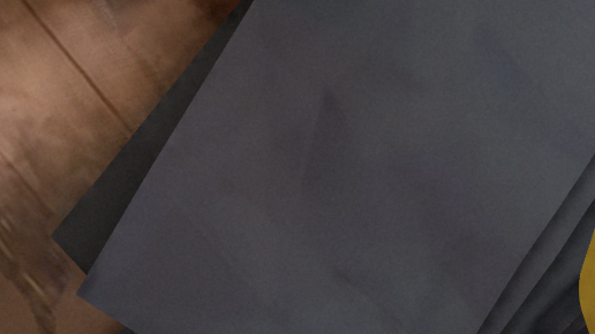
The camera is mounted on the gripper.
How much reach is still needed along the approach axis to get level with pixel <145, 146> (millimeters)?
Approx. 187 millimeters.
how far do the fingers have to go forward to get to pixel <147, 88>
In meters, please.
Approx. 0.24 meters.
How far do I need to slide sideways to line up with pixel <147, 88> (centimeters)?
Left 5 centimeters.
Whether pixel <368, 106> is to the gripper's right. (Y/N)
Y.
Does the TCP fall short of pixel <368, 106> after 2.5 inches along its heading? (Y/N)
Y.
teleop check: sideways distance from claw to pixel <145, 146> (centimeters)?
Left 4 centimeters.
